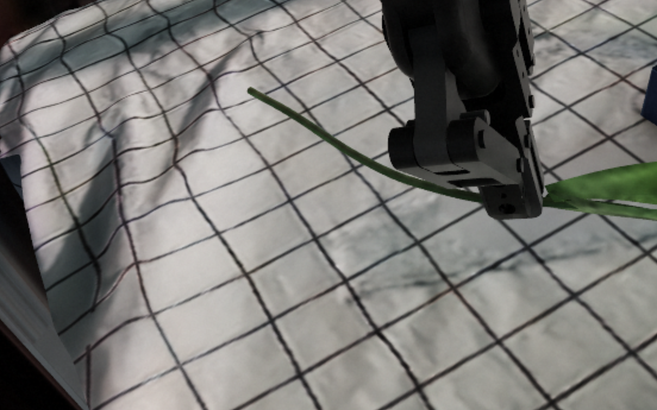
When pixel [463, 49] and pixel [479, 180] are compared by camera distance, the farther is pixel [479, 180].
Between pixel [426, 79] and pixel [471, 80], the distance is 1.9 centimeters.
From the viewpoint of this photo, pixel [429, 25] is 16.6 centimeters away.
From the viewpoint of this photo, pixel [426, 79] is 16.8 centimeters away.
The straight-line distance between pixel [429, 25] and pixel [474, 46] is 1.4 centimeters.
Relative to the camera, pixel [474, 46] sits at a depth of 16.9 centimeters.
Looking through the camera, pixel [482, 43] is about 17.7 centimeters away.
The distance from the camera to pixel [471, 80] is 17.9 centimeters.
